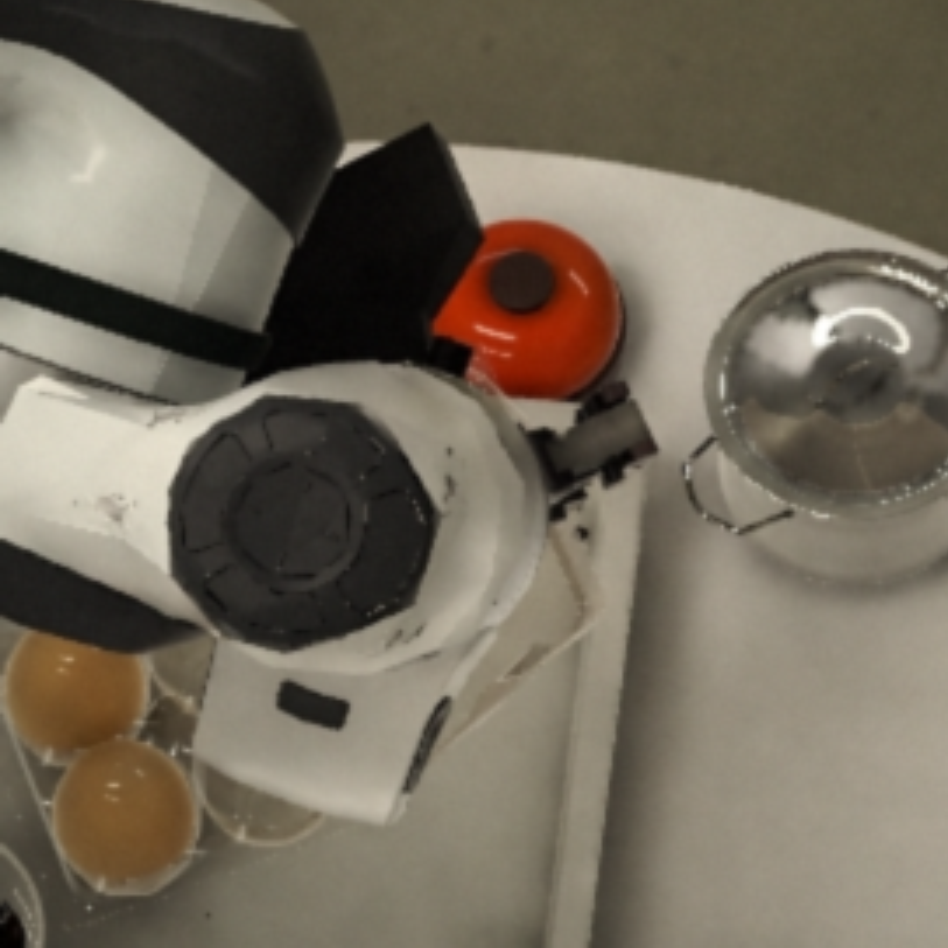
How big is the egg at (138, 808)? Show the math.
Actual size ≈ 4.5 cm
Opposite edges: (53, 808), (195, 808)
Size in pixels = 195 − 53 = 142 px
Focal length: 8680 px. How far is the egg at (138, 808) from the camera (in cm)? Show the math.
Depth = focal length × actual size ÷ size in pixels = 8680 × 4.5 ÷ 142 = 275.1 cm
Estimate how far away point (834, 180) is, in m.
3.762
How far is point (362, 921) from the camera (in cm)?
281.0
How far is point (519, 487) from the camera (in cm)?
247.8
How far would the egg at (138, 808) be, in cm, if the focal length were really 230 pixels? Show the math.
Depth = focal length × actual size ÷ size in pixels = 230 × 4.5 ÷ 142 = 7.3 cm
